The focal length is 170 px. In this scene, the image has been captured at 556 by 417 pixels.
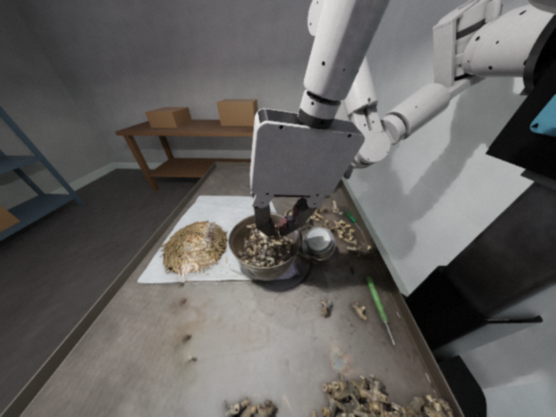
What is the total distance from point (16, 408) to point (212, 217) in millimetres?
548

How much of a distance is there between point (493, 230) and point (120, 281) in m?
0.917

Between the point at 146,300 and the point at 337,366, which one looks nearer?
the point at 337,366

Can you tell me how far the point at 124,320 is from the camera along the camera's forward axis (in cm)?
41.7

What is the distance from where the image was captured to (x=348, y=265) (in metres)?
0.535

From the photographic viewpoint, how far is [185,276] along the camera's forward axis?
49.7 centimetres

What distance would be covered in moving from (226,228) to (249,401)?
1.526 ft

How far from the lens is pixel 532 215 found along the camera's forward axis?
299 millimetres

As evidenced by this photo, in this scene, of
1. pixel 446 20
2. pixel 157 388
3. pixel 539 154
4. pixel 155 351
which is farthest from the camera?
pixel 446 20

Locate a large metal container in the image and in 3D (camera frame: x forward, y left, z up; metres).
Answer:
(241, 230), at (0.533, 0.116, -0.069)

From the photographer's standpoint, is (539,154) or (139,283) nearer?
(539,154)

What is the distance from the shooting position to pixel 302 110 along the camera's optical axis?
0.209m

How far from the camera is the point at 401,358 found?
359 mm

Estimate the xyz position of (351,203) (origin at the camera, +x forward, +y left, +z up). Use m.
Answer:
(0.766, -0.331, 0.022)

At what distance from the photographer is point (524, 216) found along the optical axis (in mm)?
310

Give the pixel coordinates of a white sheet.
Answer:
(155, 269)

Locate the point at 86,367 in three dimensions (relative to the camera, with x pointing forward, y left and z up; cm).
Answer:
(35.0, 39.4, -32.6)

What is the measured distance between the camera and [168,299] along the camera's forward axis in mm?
456

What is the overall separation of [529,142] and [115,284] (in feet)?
3.108
